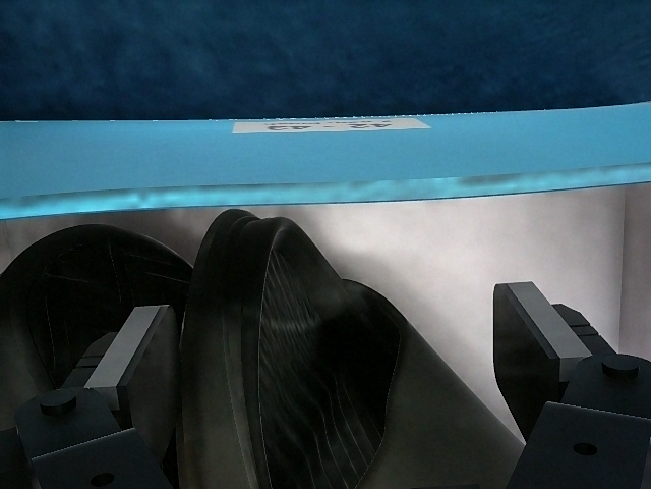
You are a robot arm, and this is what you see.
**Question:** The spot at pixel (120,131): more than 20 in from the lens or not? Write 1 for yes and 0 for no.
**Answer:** 0

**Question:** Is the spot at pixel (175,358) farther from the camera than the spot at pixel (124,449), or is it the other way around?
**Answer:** the spot at pixel (175,358)

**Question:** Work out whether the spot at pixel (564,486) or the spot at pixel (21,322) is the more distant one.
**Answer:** the spot at pixel (21,322)

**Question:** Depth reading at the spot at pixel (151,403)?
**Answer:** 5.1 in

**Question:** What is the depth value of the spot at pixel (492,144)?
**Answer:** 6.7 in

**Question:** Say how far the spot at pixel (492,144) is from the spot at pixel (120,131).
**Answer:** 3.8 in

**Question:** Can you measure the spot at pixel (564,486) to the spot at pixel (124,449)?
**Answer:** 1.9 in

